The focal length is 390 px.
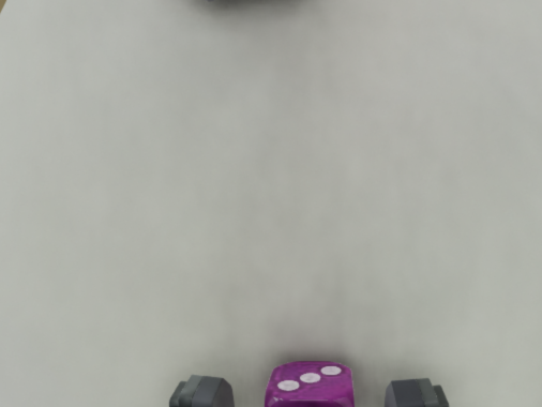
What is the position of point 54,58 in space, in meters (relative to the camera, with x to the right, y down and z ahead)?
(-0.126, -0.076, 0.189)

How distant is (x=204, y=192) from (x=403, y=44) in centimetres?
11.4

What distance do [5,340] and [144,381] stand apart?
4.11 inches

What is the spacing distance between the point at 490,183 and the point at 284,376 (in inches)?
4.91

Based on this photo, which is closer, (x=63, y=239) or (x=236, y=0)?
(x=236, y=0)

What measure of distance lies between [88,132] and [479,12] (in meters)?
0.206

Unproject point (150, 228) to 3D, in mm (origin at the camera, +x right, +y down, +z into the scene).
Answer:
(-58, 13, 183)

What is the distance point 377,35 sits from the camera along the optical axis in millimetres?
161

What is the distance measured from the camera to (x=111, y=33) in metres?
0.182

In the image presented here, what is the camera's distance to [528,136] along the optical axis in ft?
0.499

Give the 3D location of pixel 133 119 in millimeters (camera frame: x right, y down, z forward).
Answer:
(-69, -39, 182)

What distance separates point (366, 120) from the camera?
0.164 meters

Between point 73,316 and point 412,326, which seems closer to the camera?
point 412,326

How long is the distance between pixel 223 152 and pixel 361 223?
6.9cm

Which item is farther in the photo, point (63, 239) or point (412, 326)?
point (63, 239)

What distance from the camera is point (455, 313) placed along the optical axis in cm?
16.2

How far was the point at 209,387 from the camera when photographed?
14.3 cm

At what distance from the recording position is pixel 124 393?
0.192 meters

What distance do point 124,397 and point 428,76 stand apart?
9.01 inches

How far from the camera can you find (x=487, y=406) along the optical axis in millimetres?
162

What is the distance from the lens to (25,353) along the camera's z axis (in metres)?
0.203
